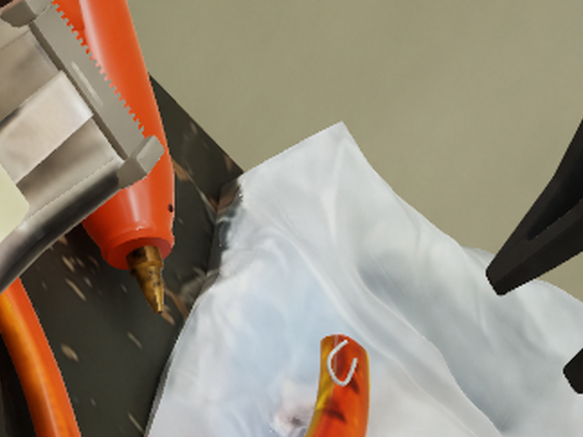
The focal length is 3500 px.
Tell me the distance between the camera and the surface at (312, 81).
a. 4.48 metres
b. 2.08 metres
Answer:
b. 2.08 metres
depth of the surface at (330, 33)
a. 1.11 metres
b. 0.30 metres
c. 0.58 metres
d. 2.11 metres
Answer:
d. 2.11 metres
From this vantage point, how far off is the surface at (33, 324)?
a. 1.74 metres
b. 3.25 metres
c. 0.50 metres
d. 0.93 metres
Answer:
d. 0.93 metres
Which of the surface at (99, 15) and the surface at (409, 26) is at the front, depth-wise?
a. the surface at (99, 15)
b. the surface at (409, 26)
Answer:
a. the surface at (99, 15)
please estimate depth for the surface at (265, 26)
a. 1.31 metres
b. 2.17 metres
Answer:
b. 2.17 metres
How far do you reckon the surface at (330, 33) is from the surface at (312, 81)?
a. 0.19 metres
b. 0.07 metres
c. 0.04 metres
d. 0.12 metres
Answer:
c. 0.04 metres
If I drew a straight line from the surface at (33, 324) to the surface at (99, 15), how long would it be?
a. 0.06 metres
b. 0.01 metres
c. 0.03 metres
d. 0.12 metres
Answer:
d. 0.12 metres
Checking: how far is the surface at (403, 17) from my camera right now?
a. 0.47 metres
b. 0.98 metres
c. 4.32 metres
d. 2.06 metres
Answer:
d. 2.06 metres
